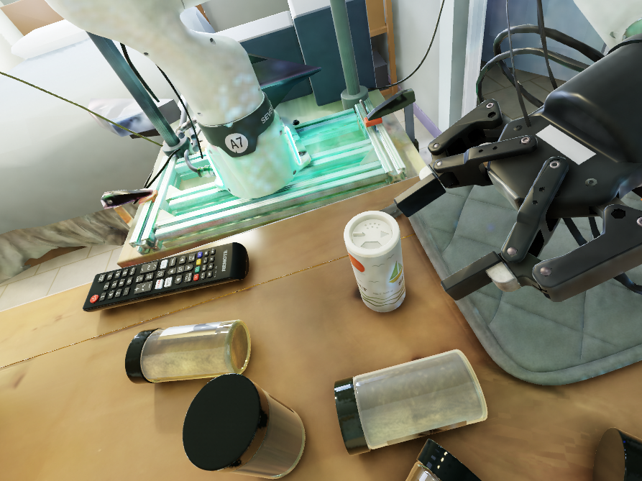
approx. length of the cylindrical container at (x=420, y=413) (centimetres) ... 7.7
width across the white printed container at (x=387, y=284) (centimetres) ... 3.9
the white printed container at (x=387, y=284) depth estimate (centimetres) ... 24.6
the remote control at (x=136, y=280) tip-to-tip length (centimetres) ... 17.8
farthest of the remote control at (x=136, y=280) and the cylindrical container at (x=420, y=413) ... remote control
